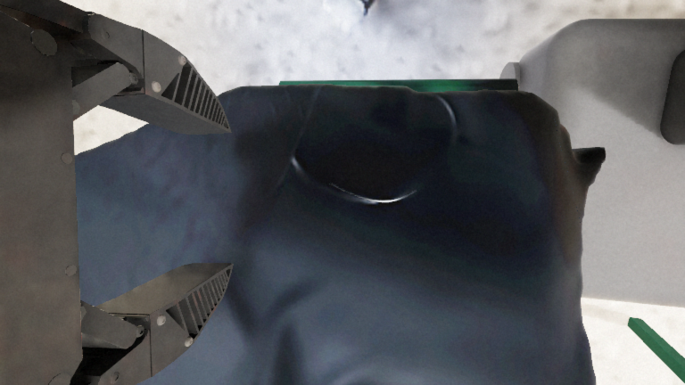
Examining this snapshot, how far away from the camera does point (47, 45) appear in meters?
0.064

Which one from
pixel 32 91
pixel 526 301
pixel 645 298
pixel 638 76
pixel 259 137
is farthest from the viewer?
pixel 645 298

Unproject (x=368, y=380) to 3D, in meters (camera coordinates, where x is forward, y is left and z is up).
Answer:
(0.194, -0.016, -0.117)

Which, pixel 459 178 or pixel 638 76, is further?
pixel 638 76

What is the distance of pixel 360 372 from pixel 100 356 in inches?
5.53

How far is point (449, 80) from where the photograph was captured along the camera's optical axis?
226 mm

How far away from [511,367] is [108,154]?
0.304 metres

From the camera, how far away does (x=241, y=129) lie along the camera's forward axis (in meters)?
0.207

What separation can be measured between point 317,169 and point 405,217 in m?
0.057

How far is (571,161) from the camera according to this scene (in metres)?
0.225

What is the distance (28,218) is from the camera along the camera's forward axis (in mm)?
60

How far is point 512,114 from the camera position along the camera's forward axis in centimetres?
19.4

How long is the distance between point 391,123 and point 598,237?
1.634 feet

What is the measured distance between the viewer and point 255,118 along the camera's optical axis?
0.207 metres

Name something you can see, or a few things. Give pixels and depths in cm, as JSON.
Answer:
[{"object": "dark fabric", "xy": [585, 169], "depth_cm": 23.3}]

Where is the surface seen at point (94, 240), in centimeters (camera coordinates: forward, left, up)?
(23.0, 18.2, -3.5)

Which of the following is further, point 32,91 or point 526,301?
point 526,301

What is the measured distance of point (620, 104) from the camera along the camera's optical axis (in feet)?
1.527
